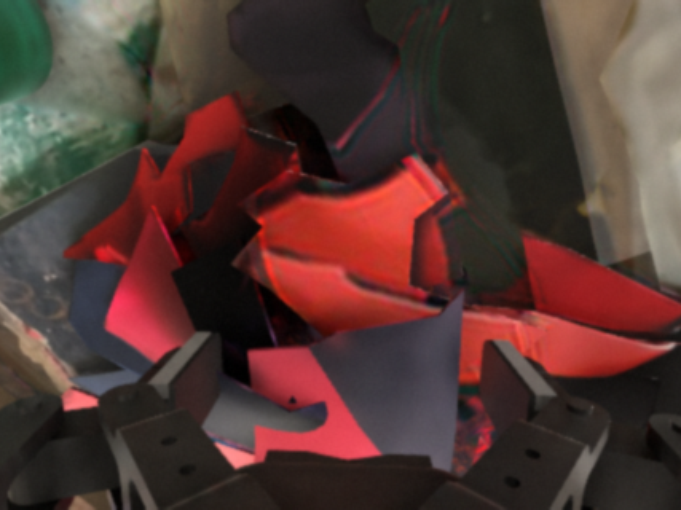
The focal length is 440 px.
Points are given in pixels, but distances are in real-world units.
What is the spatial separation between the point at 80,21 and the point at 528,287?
0.20m

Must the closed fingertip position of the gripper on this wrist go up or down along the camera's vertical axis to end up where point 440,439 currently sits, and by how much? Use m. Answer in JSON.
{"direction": "down", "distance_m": 0.035}

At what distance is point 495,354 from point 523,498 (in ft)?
0.23

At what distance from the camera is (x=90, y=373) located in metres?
0.23

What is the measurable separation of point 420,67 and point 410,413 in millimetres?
120

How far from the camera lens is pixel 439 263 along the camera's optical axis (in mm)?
179

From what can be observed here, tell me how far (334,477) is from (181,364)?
5.9cm

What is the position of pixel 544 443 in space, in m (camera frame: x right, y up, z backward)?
(0.035, -0.033, -0.076)

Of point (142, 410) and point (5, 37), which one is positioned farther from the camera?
point (5, 37)

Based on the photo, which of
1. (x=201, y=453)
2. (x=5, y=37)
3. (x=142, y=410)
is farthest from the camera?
(x=5, y=37)

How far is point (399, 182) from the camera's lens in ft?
0.47

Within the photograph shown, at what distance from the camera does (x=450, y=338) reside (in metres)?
0.14

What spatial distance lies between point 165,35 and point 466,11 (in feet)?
0.36

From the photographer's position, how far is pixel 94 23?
0.16 metres

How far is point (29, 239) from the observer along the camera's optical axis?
19.1 centimetres

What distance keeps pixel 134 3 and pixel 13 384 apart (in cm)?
20.6

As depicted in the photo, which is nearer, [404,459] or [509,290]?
[404,459]

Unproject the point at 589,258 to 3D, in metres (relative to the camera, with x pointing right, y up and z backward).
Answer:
(0.101, -0.002, -0.178)

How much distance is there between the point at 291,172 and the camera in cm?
13.0

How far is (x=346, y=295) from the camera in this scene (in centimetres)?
14.8

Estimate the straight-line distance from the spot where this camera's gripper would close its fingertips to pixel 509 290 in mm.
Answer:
82

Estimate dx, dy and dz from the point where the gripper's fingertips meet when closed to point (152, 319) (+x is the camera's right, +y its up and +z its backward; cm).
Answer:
(-7.9, 0.9, -2.6)

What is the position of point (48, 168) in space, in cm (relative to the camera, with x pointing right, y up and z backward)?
(-12.6, 3.8, -18.9)

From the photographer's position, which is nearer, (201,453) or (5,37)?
(201,453)

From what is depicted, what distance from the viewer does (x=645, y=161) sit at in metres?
0.16

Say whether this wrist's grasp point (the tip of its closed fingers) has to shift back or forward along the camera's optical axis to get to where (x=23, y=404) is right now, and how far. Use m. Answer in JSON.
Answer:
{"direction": "back", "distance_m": 0.057}

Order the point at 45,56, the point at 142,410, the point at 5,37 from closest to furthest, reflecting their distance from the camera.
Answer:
the point at 142,410
the point at 5,37
the point at 45,56
